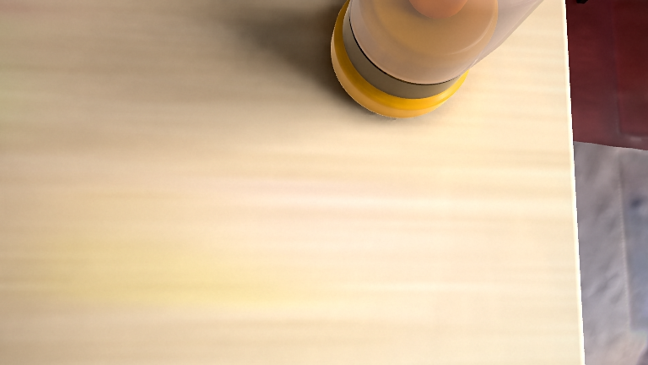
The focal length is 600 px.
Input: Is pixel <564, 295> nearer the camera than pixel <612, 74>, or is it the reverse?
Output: Pixel <564, 295> is closer to the camera.
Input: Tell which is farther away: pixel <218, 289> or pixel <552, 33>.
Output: It would be pixel <552, 33>.
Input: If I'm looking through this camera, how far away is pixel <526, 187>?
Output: 22.2 cm, roughly.
